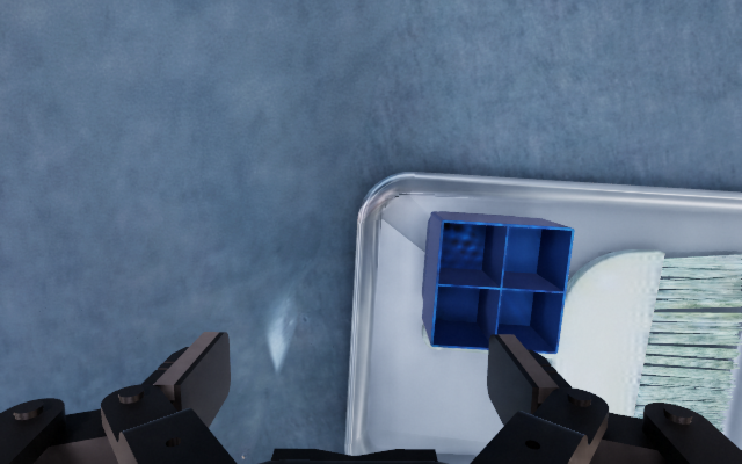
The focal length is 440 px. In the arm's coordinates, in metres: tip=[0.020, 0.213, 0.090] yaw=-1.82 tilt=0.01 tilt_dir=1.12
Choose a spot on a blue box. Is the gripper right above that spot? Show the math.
Blue box: at (463, 273)
Where the gripper would land: (364, 274)
Error right in the picture ~ 0.053 m
Error up in the picture ~ 0.006 m
Picture right, in the arm's axes = (cos(yaw), sin(yaw)) = (cos(-1.82), sin(-1.82)) = (-0.247, -0.969)
Picture up, in the arm's axes = (-sin(yaw), cos(yaw)) = (0.969, -0.247)
Move = error right * picture right + error up * picture up = 0.053 * (-0.247, -0.969) + 0.006 * (0.969, -0.247) = (-0.007, -0.053) m
Goal = tip + move = (0.020, 0.213) + (-0.007, -0.053) = (0.013, 0.160) m
Length of the move = sqrt((-0.007)**2 + (-0.053)**2) = 0.053 m
Lined up (within 0.02 m)? 0.053 >= 0.02, so no
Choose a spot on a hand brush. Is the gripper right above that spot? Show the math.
Hand brush: at (596, 349)
Where the gripper would land: (364, 274)
Error right in the picture ~ 0.143 m
Error up in the picture ~ -0.047 m
Picture right, in the arm's axes = (cos(yaw), sin(yaw)) = (cos(-1.82), sin(-1.82)) = (-0.247, -0.969)
Picture up, in the arm's axes = (-sin(yaw), cos(yaw)) = (0.969, -0.247)
Move = error right * picture right + error up * picture up = 0.143 * (-0.247, -0.969) + (-0.047) * (0.969, -0.247) = (-0.081, -0.127) m
Goal = tip + move = (0.020, 0.213) + (-0.081, -0.127) = (-0.061, 0.086) m
Length of the move = sqrt((-0.081)**2 + (-0.127)**2) = 0.151 m
Lined up (within 0.02 m)? 0.151 >= 0.02, so no
